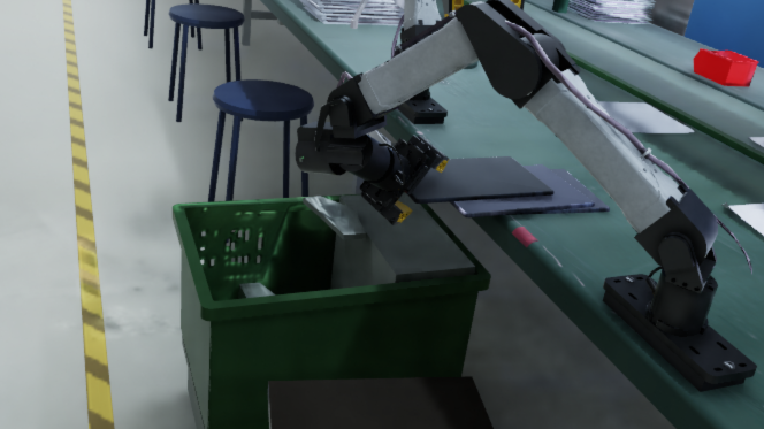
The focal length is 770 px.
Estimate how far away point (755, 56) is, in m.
2.660
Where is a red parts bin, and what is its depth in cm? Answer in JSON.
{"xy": [718, 68], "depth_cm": 214.2}
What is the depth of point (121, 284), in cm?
211.9
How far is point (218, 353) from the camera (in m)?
1.362
